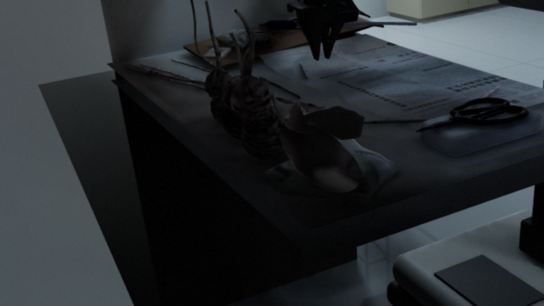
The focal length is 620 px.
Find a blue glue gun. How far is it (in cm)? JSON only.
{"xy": [282, 23], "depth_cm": 143.1}
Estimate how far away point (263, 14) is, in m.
1.51
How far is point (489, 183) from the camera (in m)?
0.80
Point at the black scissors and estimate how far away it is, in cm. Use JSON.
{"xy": [479, 111], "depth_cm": 83.9}
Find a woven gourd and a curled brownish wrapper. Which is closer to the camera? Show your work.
Woven gourd: at (255, 107), depth ≈ 77.4 cm
Curled brownish wrapper: at (309, 149), depth ≈ 66.5 cm
Compare the depths: 66.5 < 77.4
Answer: curled brownish wrapper
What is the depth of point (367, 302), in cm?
171.0
